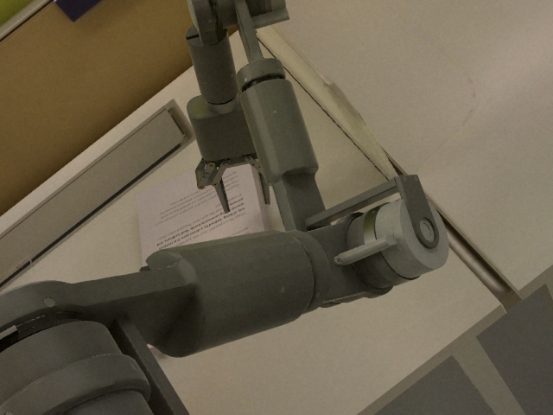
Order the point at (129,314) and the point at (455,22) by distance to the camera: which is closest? point at (129,314)
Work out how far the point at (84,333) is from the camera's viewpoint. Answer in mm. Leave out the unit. 443
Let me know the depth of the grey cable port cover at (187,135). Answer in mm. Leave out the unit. 1344
